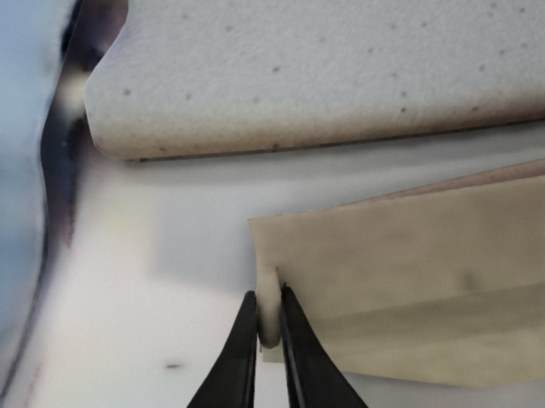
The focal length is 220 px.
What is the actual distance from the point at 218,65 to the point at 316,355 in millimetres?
113

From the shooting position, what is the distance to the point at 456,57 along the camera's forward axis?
3.85 inches

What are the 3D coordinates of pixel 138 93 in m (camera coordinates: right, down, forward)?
(-0.057, -0.047, 0.092)

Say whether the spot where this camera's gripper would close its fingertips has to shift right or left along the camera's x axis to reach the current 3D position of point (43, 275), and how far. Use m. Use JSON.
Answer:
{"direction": "left", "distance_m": 0.122}

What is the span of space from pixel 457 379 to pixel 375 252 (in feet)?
0.316

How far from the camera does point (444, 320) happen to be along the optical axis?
103mm

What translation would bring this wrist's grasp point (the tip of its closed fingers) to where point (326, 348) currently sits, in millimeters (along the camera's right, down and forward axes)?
(30, 32, 14)

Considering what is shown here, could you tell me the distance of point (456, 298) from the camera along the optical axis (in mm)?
96

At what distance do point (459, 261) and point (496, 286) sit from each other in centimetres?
1.9

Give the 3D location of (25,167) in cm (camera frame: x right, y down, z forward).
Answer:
(-11.2, -1.7, 9.8)

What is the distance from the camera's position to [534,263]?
91 millimetres

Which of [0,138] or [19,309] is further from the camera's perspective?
[19,309]

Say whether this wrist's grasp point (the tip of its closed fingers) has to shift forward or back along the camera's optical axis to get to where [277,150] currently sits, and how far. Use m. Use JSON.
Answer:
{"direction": "forward", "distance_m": 0.024}

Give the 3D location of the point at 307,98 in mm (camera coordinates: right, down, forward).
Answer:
(15, -46, 95)

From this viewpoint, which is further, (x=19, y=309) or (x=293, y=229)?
(x=19, y=309)

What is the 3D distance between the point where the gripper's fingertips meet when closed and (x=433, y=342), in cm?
9.2

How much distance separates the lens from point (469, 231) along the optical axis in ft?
0.299

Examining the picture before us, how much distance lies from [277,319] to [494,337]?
118 millimetres

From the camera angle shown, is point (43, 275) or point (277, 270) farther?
point (43, 275)

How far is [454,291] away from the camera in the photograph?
0.094 m

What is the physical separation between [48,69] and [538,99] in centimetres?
22.3

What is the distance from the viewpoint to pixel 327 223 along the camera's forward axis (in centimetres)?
9.5

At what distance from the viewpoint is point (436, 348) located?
11.3 centimetres

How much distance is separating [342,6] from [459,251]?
12.0 cm

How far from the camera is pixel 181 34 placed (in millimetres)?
95
